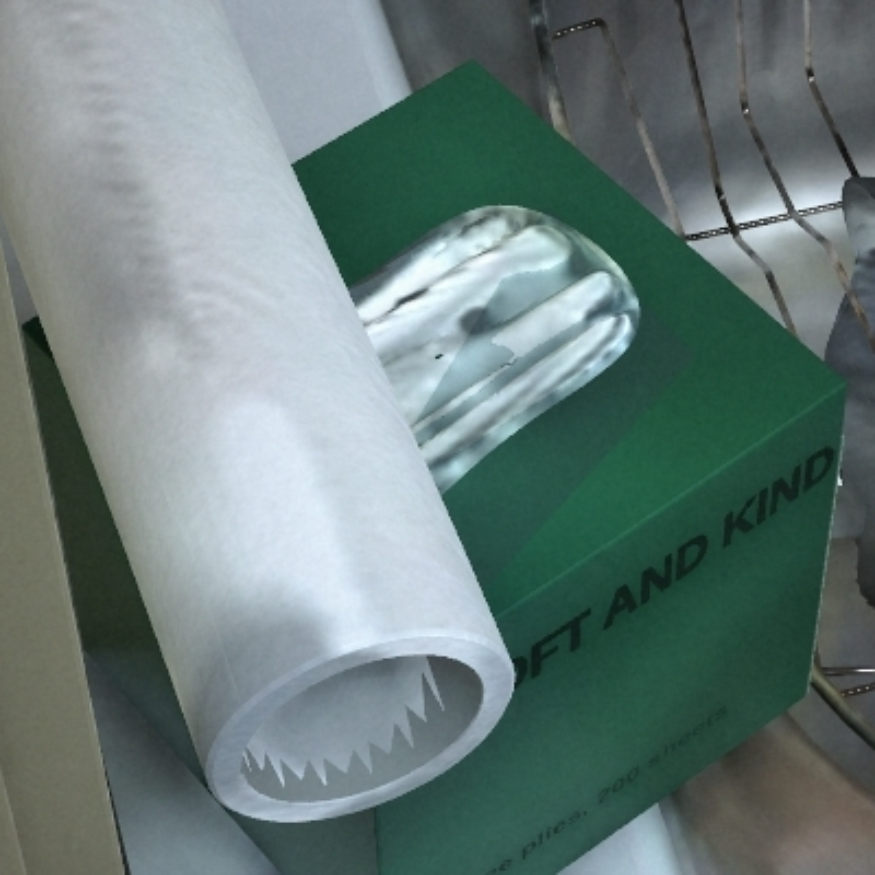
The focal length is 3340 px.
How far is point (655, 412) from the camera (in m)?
0.68
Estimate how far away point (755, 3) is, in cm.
104.2
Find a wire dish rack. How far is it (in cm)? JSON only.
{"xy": [543, 51], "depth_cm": 91.4}
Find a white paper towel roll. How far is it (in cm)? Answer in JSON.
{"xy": [110, 108], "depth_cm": 64.9}
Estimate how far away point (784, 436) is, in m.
0.68
